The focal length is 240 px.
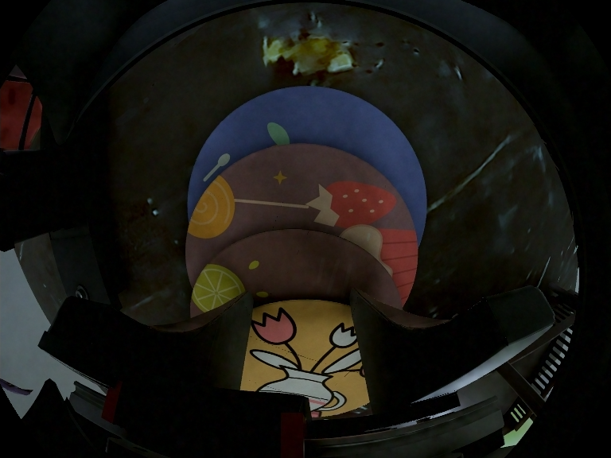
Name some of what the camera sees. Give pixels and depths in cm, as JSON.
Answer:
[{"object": "blue round mat", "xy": [278, 119], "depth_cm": 13.0}, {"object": "brown round mat", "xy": [243, 198], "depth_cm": 13.7}]

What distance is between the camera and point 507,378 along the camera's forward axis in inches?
3.31

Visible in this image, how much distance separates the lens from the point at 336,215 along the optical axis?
0.140m

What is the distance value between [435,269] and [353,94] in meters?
0.136

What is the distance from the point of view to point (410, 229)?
14.2cm

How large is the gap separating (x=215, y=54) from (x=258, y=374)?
24.2 centimetres

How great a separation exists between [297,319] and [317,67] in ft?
0.535

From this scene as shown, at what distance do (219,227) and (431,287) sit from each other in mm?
159

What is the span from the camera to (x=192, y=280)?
0.492 feet

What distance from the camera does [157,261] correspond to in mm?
154

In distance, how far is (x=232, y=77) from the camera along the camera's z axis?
12.6 centimetres

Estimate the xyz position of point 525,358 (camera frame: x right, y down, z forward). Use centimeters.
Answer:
(26.0, 15.3, 16.1)

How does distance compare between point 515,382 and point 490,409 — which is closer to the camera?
point 490,409

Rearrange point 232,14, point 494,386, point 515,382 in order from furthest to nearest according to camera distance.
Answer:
point 494,386
point 232,14
point 515,382

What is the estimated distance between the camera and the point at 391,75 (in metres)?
0.125

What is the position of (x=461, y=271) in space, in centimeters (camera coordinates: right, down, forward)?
(12.5, 3.4, 15.8)

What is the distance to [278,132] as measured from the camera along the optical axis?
13.2 centimetres

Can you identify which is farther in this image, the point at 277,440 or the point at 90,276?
the point at 90,276
